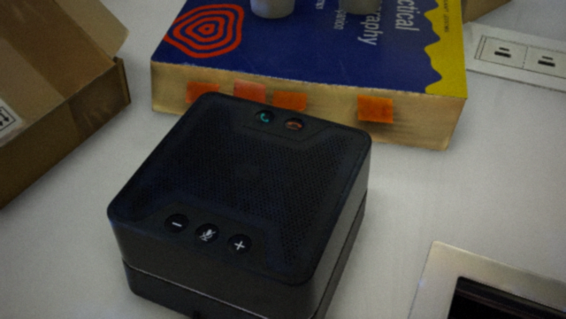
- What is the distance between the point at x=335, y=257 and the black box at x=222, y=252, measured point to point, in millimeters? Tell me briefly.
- Best guess: 68 millimetres.
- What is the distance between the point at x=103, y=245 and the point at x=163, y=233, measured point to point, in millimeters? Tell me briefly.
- Best guess: 103 millimetres.
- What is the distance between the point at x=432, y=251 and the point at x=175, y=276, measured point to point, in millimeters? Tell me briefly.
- Best guess: 164 millimetres.
